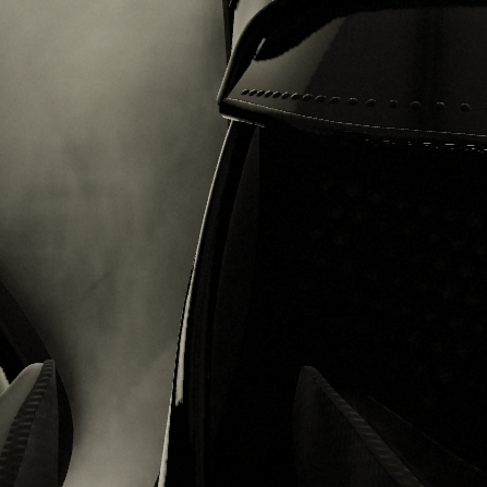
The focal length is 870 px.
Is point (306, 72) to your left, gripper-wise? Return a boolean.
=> False
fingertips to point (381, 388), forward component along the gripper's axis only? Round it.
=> 3 cm in the pointing direction.
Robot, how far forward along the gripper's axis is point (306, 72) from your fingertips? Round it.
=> Approx. 3 cm.
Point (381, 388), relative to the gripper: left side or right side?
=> Point (381, 388)? right.
